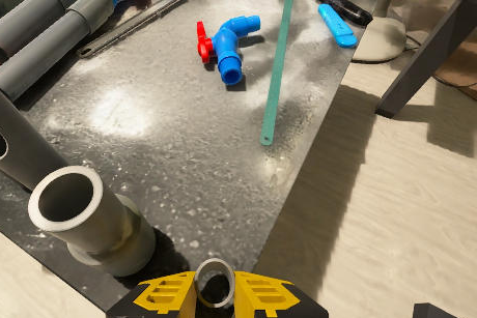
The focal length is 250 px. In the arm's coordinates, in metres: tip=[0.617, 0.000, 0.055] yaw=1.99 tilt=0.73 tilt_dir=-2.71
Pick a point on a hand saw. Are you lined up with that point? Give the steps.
Hand saw: at (127, 28)
Spot straight below the gripper: (214, 283)
Error right in the image ≈ -0.107 m
Error up in the image ≈ 0.288 m
Image right, in the arm's axes = (cos(yaw), sin(yaw)) = (cos(1.99), sin(1.99)) = (-0.407, 0.913)
Image up, in the arm's axes = (-sin(yaw), cos(yaw)) = (-0.913, -0.407)
Move = error right × image right + error up × image up = -0.107 × (-0.407, 0.913) + 0.288 × (-0.913, -0.407) = (-0.219, -0.215) m
New position = tip + move = (0.617, 0.000) + (-0.219, -0.215) = (0.398, -0.215) m
Distance to move = √((-0.219)² + (-0.215)²) = 0.307 m
Lined up (within 0.02 m)? 0.307 ≥ 0.02, so no
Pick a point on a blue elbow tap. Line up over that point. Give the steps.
Blue elbow tap: at (219, 48)
Spot straight below the gripper: (214, 283)
Error right in the image ≈ 0.006 m
Error up in the image ≈ 0.222 m
Image right, in the arm's axes = (cos(yaw), sin(yaw)) = (cos(1.99), sin(1.99)) = (-0.407, 0.913)
Image up, in the arm's axes = (-sin(yaw), cos(yaw)) = (-0.913, -0.407)
Move = error right × image right + error up × image up = 0.006 × (-0.407, 0.913) + 0.222 × (-0.913, -0.407) = (-0.205, -0.085) m
New position = tip + move = (0.617, 0.000) + (-0.205, -0.085) = (0.412, -0.085) m
Distance to move = √((-0.205)² + (-0.085)²) = 0.222 m
Lined up already (within 0.02 m)? 0.222 ≥ 0.02, so no
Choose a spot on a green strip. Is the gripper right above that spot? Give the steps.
Green strip: at (275, 98)
Spot straight below the gripper: (214, 283)
Error right in the image ≈ 0.061 m
Error up in the image ≈ 0.167 m
Image right, in the arm's axes = (cos(yaw), sin(yaw)) = (cos(1.99), sin(1.99)) = (-0.407, 0.913)
Image up, in the arm's axes = (-sin(yaw), cos(yaw)) = (-0.913, -0.407)
Move = error right × image right + error up × image up = 0.061 × (-0.407, 0.913) + 0.167 × (-0.913, -0.407) = (-0.177, -0.012) m
New position = tip + move = (0.617, 0.000) + (-0.177, -0.012) = (0.440, -0.012) m
Distance to move = √((-0.177)² + (-0.012)²) = 0.177 m
Lined up (within 0.02 m)? 0.177 ≥ 0.02, so no
